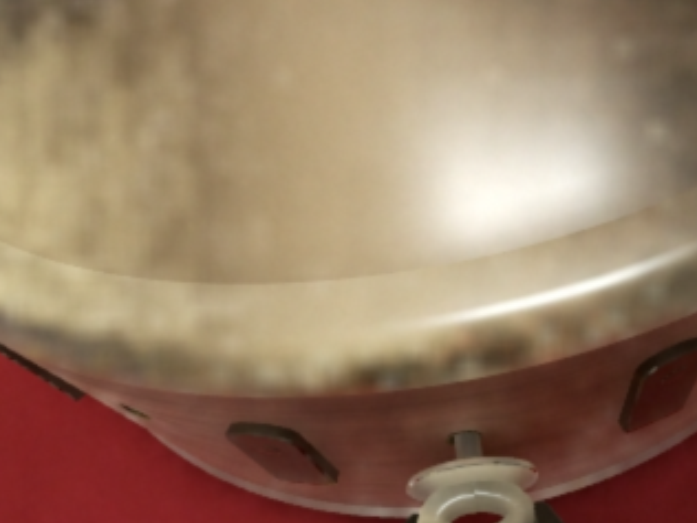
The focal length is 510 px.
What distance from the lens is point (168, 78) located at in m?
0.11

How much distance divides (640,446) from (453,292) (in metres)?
0.09

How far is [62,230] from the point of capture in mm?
116

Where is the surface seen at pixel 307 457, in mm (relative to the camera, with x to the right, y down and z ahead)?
(-8, 42, 110)

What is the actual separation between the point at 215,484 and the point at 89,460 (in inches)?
2.05

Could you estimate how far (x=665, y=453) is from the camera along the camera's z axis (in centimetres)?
13.7

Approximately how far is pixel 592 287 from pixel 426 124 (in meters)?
0.04

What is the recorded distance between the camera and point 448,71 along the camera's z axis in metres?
0.09

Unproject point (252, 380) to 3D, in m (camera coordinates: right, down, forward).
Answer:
(-0.015, 0.021, 0.091)

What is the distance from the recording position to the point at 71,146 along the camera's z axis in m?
0.12

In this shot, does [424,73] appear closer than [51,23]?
Yes

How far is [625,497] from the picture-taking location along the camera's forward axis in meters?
0.13

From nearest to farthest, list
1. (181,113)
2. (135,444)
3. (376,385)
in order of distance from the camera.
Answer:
(376,385) < (181,113) < (135,444)

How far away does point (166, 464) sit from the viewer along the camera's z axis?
0.19 m

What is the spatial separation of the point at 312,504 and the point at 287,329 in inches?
3.78

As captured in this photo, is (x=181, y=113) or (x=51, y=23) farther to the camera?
(x=51, y=23)

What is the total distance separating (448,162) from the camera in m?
0.09

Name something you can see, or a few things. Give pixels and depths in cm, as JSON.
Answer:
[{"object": "small off-white ring peg", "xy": [492, 488], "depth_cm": 9.4}]
